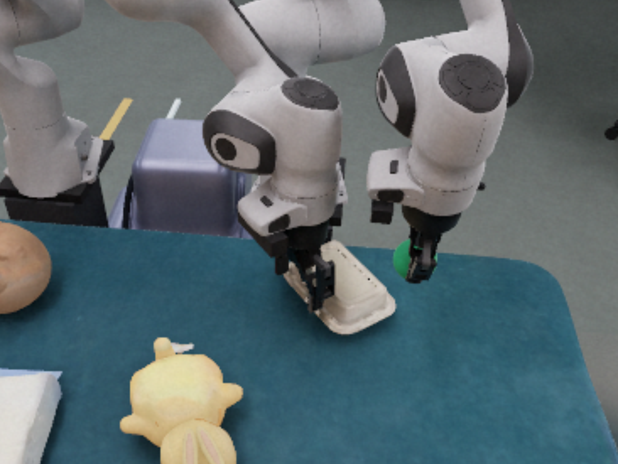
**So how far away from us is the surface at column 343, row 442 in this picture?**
839 millimetres

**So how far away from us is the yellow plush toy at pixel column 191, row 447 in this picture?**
724 millimetres

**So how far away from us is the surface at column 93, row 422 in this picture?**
837 millimetres

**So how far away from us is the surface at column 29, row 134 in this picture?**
1114 millimetres

